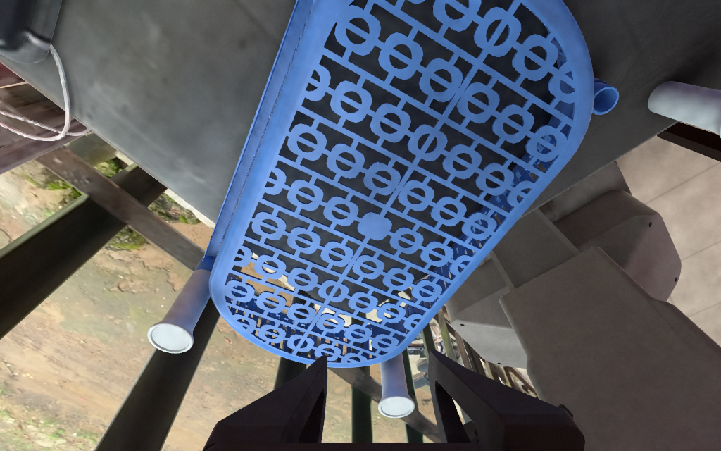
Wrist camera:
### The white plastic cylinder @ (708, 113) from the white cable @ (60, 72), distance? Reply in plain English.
Estimated: 41.3 centimetres.

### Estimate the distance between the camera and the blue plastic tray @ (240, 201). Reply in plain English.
Depth: 22.8 centimetres.

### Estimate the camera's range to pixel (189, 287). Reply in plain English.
It's roughly 27.7 centimetres from the lens.

